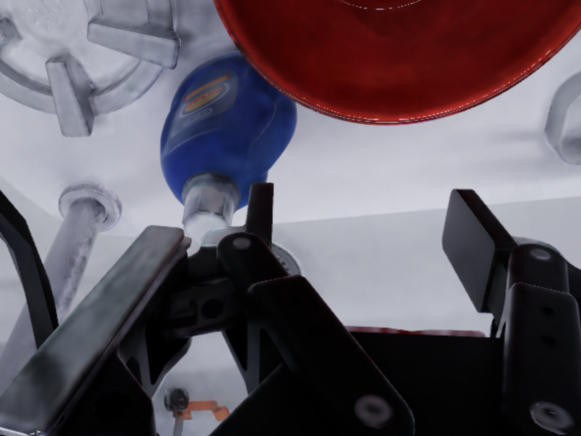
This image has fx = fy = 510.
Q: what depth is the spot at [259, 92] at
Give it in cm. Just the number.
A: 25.5
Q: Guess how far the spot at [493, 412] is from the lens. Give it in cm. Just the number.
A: 8.5
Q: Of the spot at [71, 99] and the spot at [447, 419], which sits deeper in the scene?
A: spot at [71, 99]
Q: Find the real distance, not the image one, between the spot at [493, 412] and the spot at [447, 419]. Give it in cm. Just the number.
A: 0.8
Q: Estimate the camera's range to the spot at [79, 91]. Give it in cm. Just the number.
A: 28.3
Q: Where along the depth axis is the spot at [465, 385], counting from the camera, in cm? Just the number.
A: 9.0
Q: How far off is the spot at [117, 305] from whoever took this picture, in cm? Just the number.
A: 9.4
